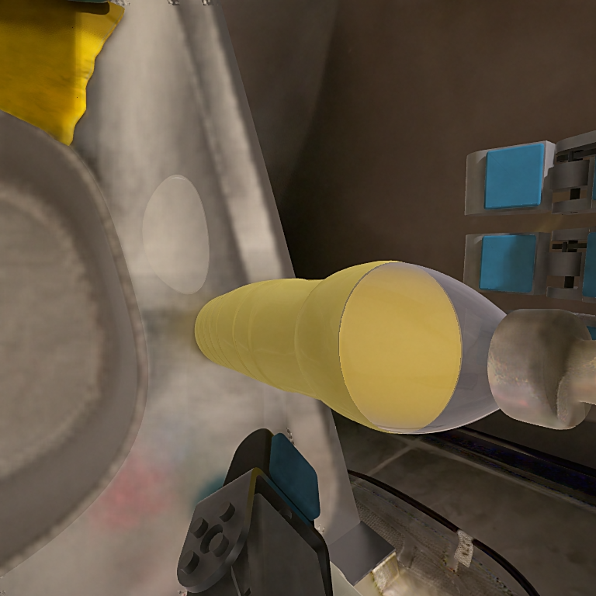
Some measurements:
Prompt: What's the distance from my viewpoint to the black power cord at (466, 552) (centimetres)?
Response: 25.5 centimetres

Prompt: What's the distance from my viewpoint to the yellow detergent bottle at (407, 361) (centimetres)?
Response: 9.2 centimetres

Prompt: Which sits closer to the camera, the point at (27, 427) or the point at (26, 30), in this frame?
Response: the point at (26, 30)

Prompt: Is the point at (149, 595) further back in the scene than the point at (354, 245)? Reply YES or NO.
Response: NO

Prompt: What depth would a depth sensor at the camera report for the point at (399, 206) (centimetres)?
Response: 30.5 centimetres

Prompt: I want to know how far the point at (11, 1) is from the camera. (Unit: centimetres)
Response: 22.8 centimetres

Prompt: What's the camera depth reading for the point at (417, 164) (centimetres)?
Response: 27.8 centimetres

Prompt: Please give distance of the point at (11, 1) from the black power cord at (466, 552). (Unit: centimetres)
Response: 49.1 centimetres

